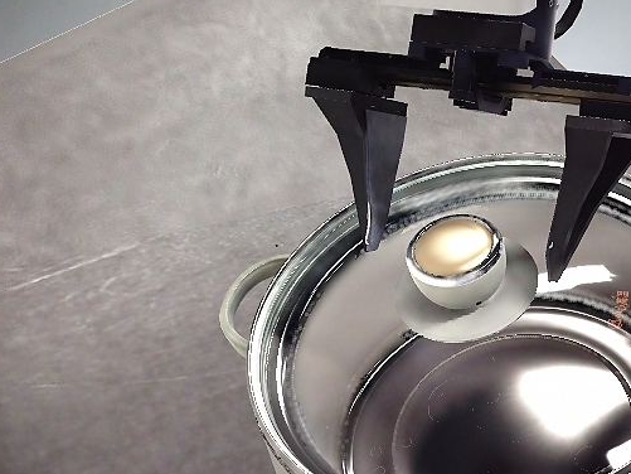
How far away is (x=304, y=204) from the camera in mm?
1002

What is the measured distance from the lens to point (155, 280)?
98.8 cm

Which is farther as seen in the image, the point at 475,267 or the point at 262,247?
the point at 262,247

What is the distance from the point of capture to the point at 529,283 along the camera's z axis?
2.192 ft

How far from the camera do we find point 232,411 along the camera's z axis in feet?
2.901

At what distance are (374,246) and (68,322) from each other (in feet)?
1.162

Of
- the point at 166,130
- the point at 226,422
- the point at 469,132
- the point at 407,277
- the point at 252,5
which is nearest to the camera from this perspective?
the point at 407,277

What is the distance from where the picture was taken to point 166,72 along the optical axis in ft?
3.808

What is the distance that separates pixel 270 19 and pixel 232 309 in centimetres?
45.2

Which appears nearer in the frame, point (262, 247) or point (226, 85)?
point (262, 247)

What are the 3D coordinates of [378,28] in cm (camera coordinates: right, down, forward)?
(5.0, -16.4, 112.6)

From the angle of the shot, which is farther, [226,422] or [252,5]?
[252,5]

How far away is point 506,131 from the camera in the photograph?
3.277ft

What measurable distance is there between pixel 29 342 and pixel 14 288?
0.060 metres

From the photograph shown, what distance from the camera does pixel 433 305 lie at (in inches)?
26.44

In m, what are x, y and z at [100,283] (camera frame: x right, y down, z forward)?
(-0.150, 0.032, 1.002)

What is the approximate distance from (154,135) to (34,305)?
177mm

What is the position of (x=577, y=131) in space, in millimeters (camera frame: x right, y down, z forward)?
(113, -45, 613)

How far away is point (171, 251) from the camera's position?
100.5cm

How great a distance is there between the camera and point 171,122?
3.645ft

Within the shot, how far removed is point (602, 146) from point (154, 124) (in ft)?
1.848

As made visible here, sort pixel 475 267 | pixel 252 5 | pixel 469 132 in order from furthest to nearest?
pixel 252 5, pixel 469 132, pixel 475 267

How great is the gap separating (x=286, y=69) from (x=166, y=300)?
24.2 centimetres
